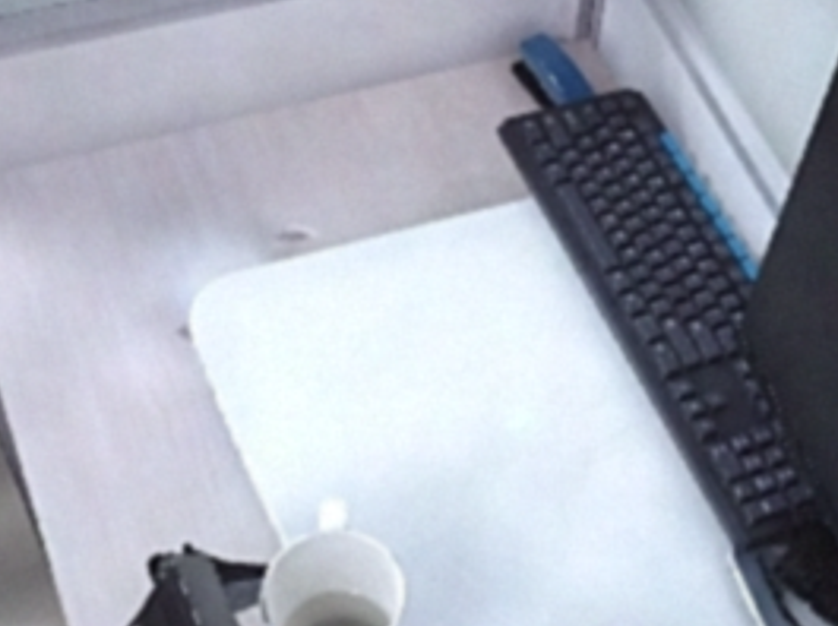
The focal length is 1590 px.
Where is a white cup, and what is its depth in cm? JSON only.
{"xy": [317, 605], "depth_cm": 98.8}
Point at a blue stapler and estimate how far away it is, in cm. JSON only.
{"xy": [551, 61], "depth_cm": 146.8}
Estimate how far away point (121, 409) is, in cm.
126.5
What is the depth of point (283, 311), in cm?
126.7
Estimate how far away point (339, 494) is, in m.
1.186
